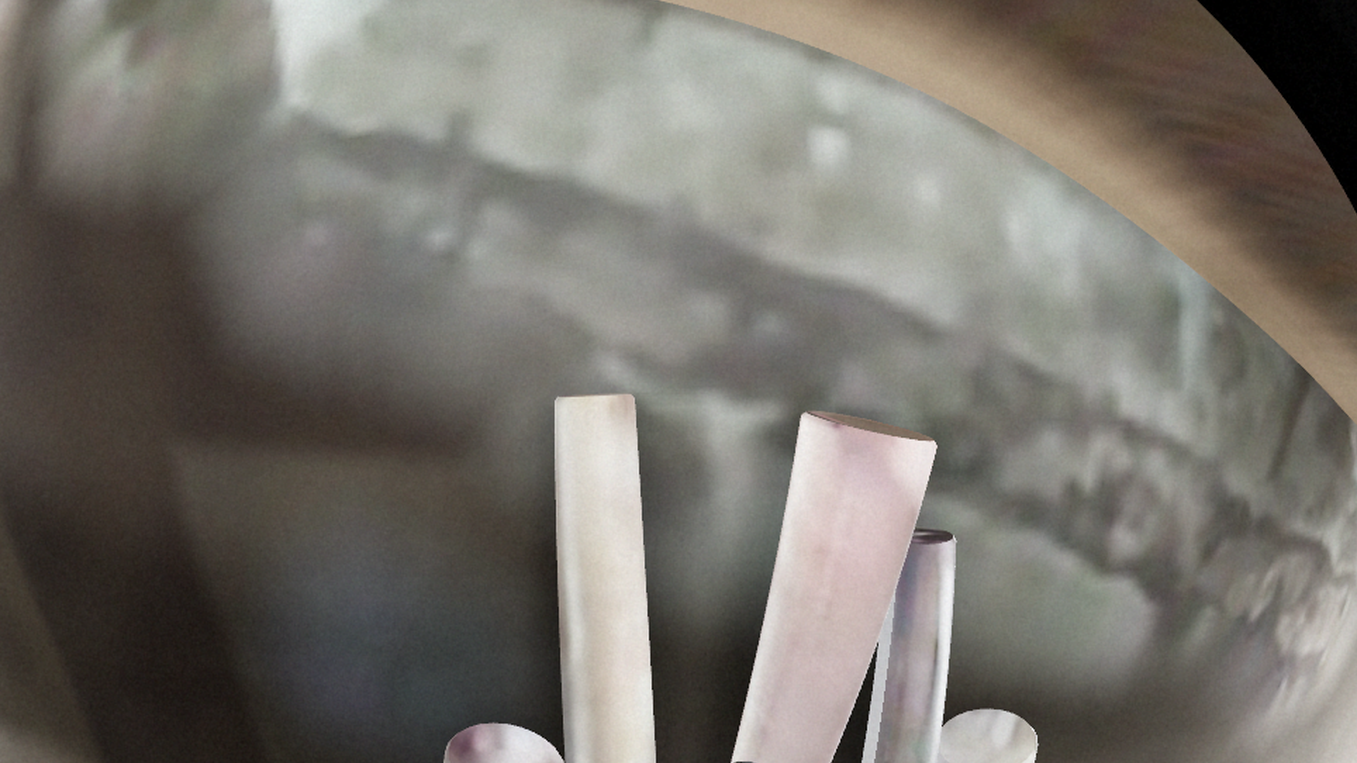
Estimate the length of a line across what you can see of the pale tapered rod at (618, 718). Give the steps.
Real span ≈ 1.6 cm
Opposite edges: (563, 722), (652, 717)
Apparent span = √((652 − 563)² + (722 − 717)²) = 89 px
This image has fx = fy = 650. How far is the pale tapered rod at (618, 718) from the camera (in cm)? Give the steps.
Distance = focal length × real span ÷ apparent span = 650 × 1.6 ÷ 89 = 11.7 cm
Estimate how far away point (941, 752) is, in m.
0.12
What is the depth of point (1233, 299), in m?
0.11
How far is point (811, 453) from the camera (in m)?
0.10
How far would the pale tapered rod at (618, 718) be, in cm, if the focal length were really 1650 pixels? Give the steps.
Distance = focal length × real span ÷ apparent span = 1650 × 1.6 ÷ 89 = 29.7 cm
